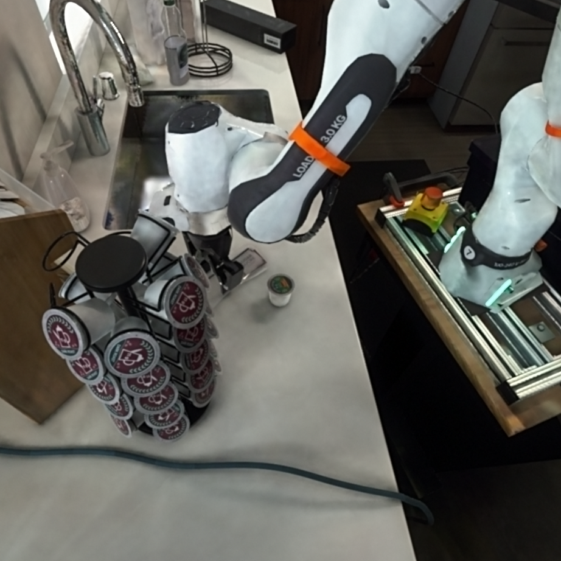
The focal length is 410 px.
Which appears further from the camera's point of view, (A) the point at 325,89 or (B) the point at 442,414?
(B) the point at 442,414

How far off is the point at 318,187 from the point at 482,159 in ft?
1.975

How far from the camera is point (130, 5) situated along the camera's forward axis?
1.130 metres

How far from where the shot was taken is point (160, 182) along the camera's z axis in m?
1.191

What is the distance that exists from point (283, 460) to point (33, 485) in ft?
1.161

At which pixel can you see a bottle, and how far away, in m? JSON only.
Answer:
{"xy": [173, 56], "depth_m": 1.117}

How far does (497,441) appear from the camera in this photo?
150.1cm

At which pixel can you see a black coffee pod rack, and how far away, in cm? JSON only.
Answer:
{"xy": [96, 265], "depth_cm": 37.7}

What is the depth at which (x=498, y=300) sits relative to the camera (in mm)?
849

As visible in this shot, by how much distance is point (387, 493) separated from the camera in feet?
1.890

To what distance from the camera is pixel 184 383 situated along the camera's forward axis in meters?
0.525

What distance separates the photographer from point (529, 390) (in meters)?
0.746

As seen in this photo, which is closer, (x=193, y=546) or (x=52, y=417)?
(x=193, y=546)

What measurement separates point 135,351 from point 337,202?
75.52 inches

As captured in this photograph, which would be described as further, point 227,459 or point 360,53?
point 227,459

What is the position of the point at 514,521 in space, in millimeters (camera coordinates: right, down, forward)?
(764, 785, 1362)

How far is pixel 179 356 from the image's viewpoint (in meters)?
0.463

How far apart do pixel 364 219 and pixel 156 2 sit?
2.808 feet

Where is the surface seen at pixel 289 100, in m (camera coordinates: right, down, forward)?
(0.025, -0.531, 1.182)

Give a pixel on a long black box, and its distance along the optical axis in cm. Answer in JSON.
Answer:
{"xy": [226, 20], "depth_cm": 138.0}
